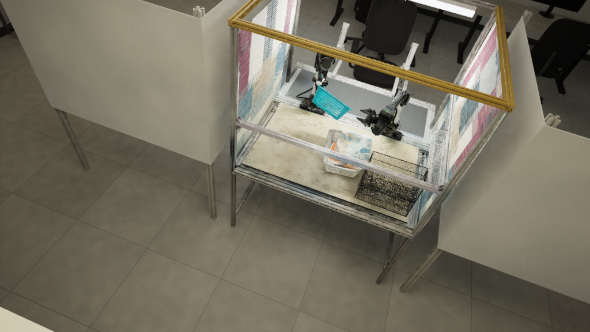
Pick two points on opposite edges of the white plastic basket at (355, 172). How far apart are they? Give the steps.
Actual size ≈ 22.8 cm
Edge pixels: (323, 162), (356, 174)
Size in pixels = √((356 - 323)² + (174 - 162)²) = 35 px
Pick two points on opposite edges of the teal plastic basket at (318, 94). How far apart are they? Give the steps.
Actual size ≈ 21.7 cm
Edge pixels: (315, 93), (344, 114)
Size in pixels = √((344 - 315)² + (114 - 93)²) = 36 px
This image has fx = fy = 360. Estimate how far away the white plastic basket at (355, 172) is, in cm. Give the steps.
Depth = focal length · actual size / size in pixels = 360 · 22.8 / 35 = 234.5 cm
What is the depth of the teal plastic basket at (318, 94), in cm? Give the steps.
Depth = focal length · actual size / size in pixels = 360 · 21.7 / 36 = 217.0 cm
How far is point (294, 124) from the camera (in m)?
2.63
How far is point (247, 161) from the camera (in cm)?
233.1
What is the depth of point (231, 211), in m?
2.70
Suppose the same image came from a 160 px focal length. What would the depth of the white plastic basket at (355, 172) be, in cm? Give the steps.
Depth = focal length · actual size / size in pixels = 160 · 22.8 / 35 = 104.2 cm
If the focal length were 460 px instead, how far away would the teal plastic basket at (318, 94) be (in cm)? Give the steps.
Depth = focal length · actual size / size in pixels = 460 · 21.7 / 36 = 277.3 cm
